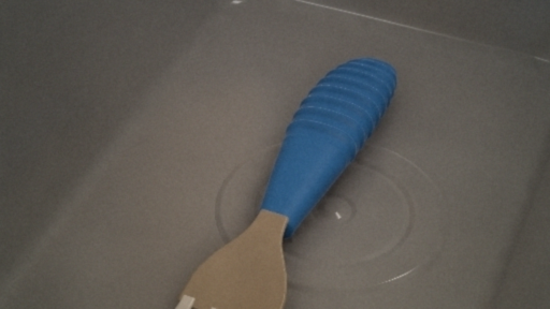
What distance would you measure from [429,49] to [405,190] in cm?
7.1

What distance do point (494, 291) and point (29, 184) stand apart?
126 mm

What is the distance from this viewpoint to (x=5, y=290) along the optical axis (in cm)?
33.4

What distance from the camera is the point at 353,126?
363mm

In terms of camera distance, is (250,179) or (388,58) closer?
(250,179)

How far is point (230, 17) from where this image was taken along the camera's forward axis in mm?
432

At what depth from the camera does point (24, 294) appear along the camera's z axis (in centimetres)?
33.4

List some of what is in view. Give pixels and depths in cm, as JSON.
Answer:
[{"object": "blue fork", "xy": [346, 130], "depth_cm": 36.1}]

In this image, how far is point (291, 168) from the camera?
351 millimetres

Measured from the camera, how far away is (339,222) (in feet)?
1.172

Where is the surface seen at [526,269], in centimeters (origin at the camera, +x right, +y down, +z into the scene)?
(6.2, 2.9, 32.2)

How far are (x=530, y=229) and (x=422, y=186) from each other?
0.120ft

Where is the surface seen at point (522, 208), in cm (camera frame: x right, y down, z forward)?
(6.9, 1.5, 36.3)

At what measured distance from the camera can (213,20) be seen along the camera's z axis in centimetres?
42.9

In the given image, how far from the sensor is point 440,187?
14.57 inches

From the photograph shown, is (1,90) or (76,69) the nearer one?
(1,90)

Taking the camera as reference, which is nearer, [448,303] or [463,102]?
[448,303]

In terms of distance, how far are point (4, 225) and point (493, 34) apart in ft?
0.564
